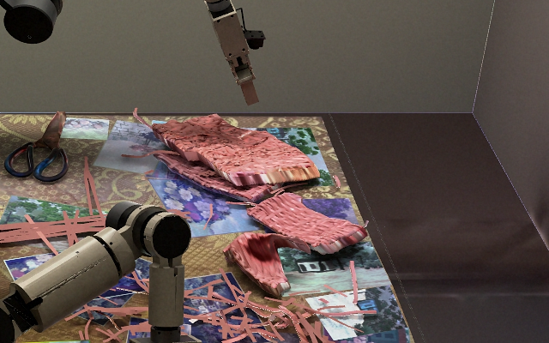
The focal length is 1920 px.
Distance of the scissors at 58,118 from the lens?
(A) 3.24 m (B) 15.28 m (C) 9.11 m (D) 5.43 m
A
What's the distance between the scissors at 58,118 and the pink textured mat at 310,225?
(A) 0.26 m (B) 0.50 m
B
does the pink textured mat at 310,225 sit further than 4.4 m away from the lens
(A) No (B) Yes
A
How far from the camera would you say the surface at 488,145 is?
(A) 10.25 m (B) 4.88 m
B
